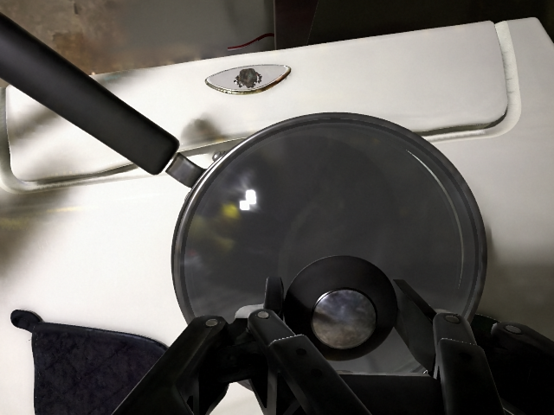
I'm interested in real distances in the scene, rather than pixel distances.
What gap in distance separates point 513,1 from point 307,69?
1218 mm

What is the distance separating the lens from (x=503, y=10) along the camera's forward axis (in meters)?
1.091

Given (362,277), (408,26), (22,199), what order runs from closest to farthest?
1. (362,277)
2. (22,199)
3. (408,26)

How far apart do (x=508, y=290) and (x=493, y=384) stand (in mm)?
317

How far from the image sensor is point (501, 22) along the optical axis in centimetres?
35.6

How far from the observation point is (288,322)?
0.149 meters

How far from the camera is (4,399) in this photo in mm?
355

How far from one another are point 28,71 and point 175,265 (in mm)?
129

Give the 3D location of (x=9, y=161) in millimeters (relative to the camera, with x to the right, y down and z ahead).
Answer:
(-294, -51, 344)

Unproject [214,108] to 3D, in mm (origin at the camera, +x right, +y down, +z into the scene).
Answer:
(-67, -105, 333)

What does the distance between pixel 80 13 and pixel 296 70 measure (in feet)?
3.813

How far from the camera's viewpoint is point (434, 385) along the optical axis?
88 mm

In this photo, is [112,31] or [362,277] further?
[112,31]

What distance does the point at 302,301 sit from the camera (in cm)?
14.3

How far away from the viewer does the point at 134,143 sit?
0.597 feet

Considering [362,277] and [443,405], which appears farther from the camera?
[362,277]

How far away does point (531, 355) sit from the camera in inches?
3.96
